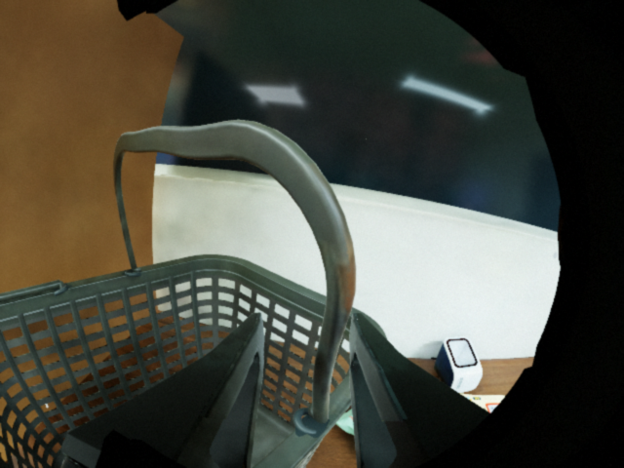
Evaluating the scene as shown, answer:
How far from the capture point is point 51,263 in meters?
0.28

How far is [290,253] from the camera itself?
0.57m

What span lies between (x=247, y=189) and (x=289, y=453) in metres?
0.49

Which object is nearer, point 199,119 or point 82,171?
point 82,171

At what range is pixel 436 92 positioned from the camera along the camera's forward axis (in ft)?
1.62

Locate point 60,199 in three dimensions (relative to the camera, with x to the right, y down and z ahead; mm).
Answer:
(-393, -54, 293)

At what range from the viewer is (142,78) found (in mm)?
403

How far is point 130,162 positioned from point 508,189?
84.7 centimetres

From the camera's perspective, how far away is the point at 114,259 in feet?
1.49

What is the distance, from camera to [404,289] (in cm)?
56.8

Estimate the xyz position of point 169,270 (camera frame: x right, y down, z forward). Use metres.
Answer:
(-0.194, 0.050, 0.331)

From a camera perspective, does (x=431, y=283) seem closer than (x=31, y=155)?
No

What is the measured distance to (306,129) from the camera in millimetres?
540

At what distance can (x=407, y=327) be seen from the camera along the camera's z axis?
1.940 feet

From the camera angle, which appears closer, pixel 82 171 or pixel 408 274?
pixel 82 171

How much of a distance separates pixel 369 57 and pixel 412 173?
273 millimetres

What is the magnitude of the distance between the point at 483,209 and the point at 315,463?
0.62 metres
